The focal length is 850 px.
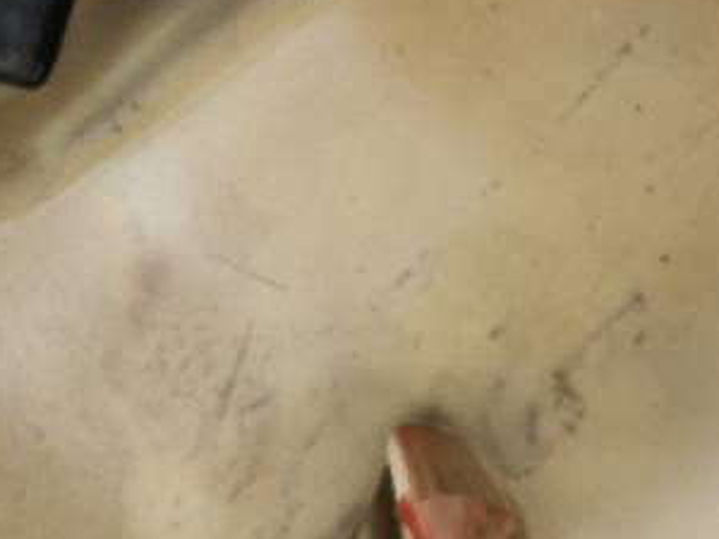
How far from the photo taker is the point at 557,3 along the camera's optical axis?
0.25 m

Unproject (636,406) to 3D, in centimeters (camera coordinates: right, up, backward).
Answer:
(8.6, -4.3, -27.4)

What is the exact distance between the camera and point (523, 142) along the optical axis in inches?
10.15

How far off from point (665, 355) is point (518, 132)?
0.08 meters

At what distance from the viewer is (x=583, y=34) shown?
255mm

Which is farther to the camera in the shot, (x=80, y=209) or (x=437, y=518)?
(x=80, y=209)

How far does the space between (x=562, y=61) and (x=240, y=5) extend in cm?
9.6

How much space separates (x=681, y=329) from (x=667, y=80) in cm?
7.6

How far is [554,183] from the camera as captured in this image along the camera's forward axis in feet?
0.85

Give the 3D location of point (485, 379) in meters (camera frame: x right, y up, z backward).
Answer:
(0.039, -0.034, -0.268)

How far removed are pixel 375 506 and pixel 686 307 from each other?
0.11 m

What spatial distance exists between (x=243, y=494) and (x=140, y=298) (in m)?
0.07

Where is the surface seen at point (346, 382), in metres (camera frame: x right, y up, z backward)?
(-0.004, -0.035, -0.264)

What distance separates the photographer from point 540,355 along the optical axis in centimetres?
26.9

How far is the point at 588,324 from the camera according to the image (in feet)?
0.88

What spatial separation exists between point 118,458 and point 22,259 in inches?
2.69

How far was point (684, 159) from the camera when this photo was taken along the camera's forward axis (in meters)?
0.26

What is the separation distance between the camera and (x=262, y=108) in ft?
0.82

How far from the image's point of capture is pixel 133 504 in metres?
0.26
